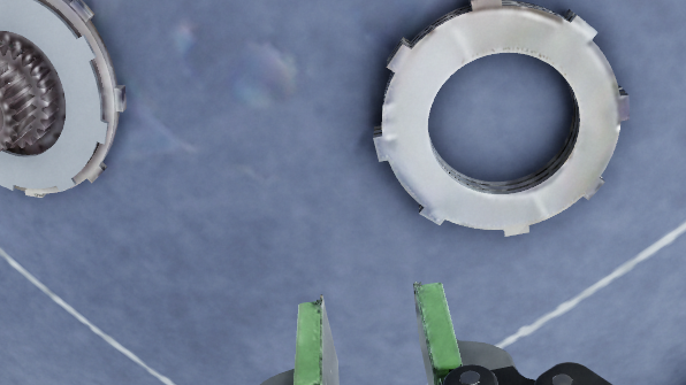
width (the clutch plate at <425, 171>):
9.7 centimetres
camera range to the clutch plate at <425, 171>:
23.3 centimetres
